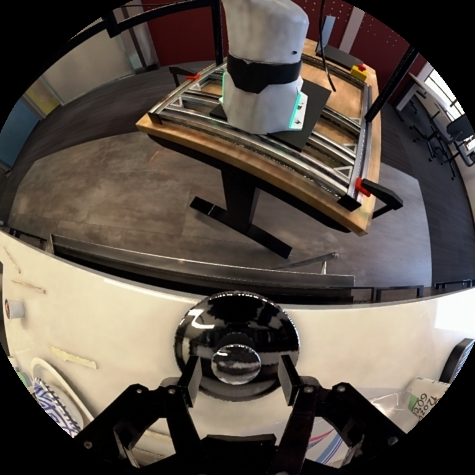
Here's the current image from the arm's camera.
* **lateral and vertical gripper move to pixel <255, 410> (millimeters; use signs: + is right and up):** [20, -107]
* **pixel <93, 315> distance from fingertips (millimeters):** 198
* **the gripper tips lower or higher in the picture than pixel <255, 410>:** higher
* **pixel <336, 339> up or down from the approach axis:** down
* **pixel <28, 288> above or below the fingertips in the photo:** above
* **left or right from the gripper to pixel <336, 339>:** right
